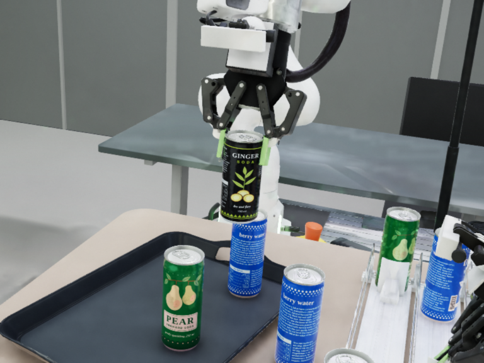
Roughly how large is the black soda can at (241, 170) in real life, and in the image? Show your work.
Actual size ~ 12.6 cm
Endpoints: (238, 223), (244, 129)
Size in pixels = sqrt((244 - 238)**2 + (223 - 129)**2) = 94 px
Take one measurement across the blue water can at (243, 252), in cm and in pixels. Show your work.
Actual size ~ 5.1 cm
Endpoints: (230, 251), (264, 254)
Size in pixels = sqrt((264 - 230)**2 + (254 - 251)**2) = 34 px
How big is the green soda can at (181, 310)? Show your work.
Actual size ~ 13.8 cm
Endpoints: (180, 351), (184, 245)
Size in pixels = sqrt((184 - 180)**2 + (351 - 245)**2) = 106 px
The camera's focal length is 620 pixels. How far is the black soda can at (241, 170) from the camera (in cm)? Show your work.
Depth = focal length * actual size / size in pixels = 620 * 12.6 / 94 = 83.1 cm
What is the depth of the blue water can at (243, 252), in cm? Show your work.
Depth = focal length * actual size / size in pixels = 620 * 5.1 / 34 = 93.0 cm
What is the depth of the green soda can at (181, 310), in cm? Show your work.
Depth = focal length * actual size / size in pixels = 620 * 13.8 / 106 = 80.7 cm
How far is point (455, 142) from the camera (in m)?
1.327
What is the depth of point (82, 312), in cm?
88.6
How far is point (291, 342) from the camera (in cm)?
77.6
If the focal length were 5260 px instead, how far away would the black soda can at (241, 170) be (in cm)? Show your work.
Depth = focal length * actual size / size in pixels = 5260 * 12.6 / 94 = 705.1 cm
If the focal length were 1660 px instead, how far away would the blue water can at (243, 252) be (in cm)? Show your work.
Depth = focal length * actual size / size in pixels = 1660 * 5.1 / 34 = 249.0 cm
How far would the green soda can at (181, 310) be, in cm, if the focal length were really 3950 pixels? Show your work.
Depth = focal length * actual size / size in pixels = 3950 * 13.8 / 106 = 514.2 cm
